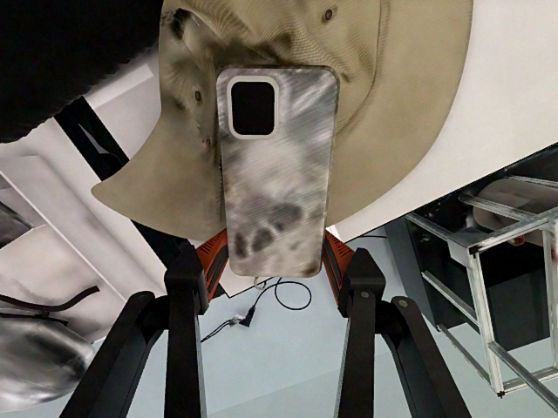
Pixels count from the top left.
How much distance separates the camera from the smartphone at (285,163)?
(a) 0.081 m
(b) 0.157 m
b

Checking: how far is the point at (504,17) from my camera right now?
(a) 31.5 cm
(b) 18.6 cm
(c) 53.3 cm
b

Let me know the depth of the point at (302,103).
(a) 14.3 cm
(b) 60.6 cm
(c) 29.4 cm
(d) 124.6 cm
a

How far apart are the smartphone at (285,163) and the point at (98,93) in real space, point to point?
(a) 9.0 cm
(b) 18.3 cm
b

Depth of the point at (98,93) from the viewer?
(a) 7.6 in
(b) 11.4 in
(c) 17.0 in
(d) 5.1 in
a

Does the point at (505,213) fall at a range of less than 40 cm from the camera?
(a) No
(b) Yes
a

